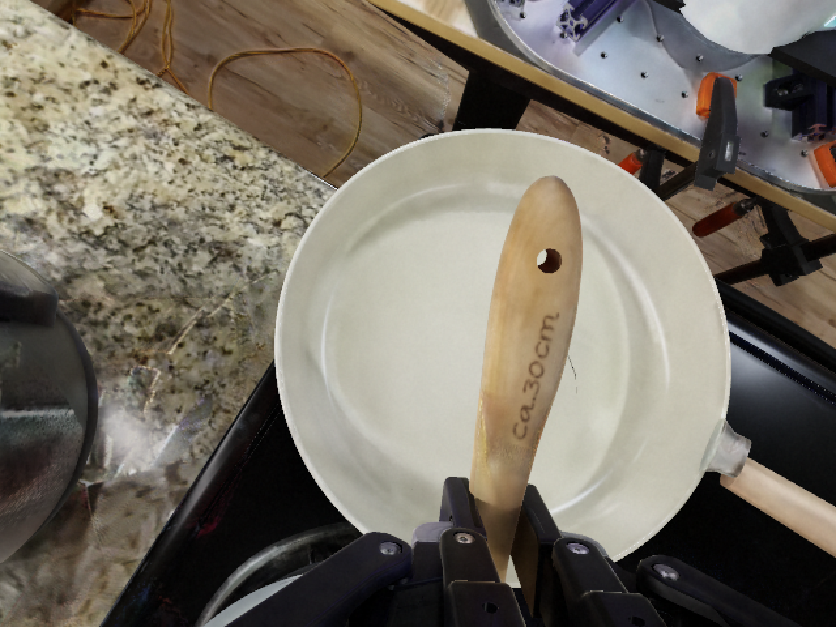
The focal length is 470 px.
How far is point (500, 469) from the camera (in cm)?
13.5
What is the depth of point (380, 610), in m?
0.103
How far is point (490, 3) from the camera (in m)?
0.425
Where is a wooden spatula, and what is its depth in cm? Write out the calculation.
Pixel: (524, 320)
Edge pixels: (482, 370), (558, 384)
Span in pixels = √((558 - 482)² + (384 - 370)²) = 77 px
True span ≈ 2.1 cm
Depth = focal length · true span / span in pixels = 470 · 2.1 / 77 = 12.8 cm
